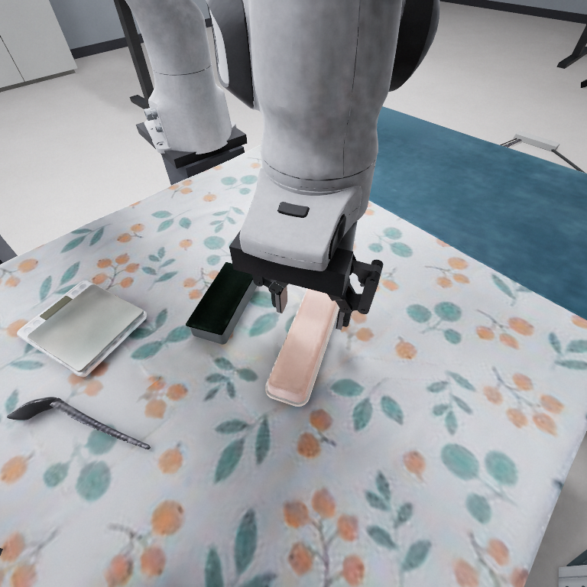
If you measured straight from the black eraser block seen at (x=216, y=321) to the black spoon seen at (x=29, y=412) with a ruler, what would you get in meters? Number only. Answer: 0.217
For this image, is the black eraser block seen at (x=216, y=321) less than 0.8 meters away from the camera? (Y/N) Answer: Y.
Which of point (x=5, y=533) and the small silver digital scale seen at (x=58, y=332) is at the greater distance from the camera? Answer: small silver digital scale seen at (x=58, y=332)
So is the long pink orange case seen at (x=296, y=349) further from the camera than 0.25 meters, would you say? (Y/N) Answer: Y.
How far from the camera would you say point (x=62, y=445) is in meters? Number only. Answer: 0.357
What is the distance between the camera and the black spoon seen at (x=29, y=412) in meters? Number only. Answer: 0.373
